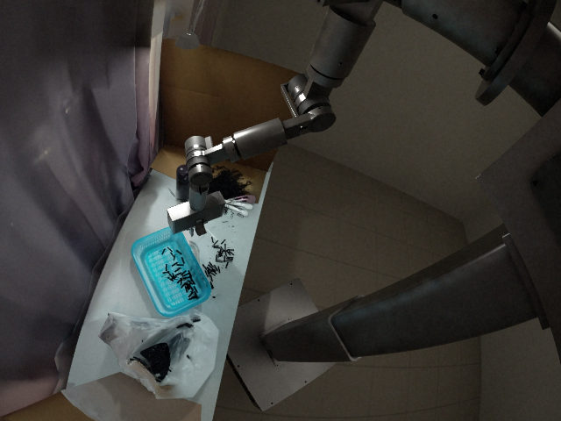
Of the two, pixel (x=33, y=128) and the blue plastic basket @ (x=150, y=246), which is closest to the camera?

pixel (x=33, y=128)

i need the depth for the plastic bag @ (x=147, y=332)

roughly 25.8 inches

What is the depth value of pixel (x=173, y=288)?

roughly 32.5 inches

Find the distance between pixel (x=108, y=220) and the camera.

roughly 31.1 inches

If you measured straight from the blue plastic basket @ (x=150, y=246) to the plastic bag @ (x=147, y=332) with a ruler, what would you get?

roughly 12.6 inches

